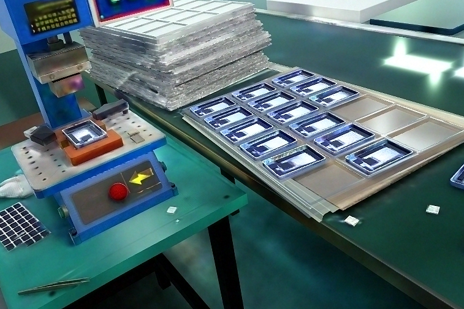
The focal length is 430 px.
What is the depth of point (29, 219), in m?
0.866
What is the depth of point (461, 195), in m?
0.672
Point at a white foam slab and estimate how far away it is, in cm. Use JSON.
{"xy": [348, 2], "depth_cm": 163.8}
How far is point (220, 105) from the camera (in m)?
1.067
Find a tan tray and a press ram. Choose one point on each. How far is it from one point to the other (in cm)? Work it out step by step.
Tan tray: pixel (434, 131), depth ≈ 81.0 cm
Press ram: pixel (63, 76), depth ≈ 80.1 cm
Gap across the image ≈ 70.3 cm
Depth gap = 81.0 − 80.1 = 0.9 cm
Straight-line distance = √(gap across the image² + depth gap²) = √(70.3² + 0.9²) = 70.3 cm
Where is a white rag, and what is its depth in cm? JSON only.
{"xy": [19, 183], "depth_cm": 96.5}
